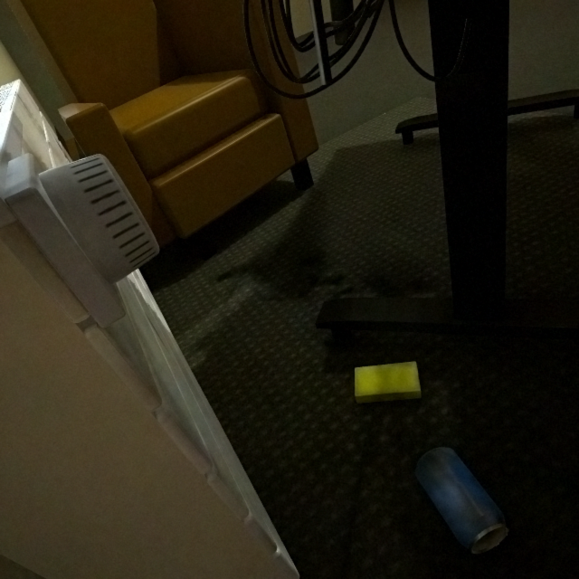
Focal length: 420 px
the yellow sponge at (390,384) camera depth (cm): 75.0
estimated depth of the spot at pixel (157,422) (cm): 25.2
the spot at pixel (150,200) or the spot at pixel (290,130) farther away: spot at pixel (290,130)
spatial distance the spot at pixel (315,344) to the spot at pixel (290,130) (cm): 77.0
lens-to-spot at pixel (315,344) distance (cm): 91.3
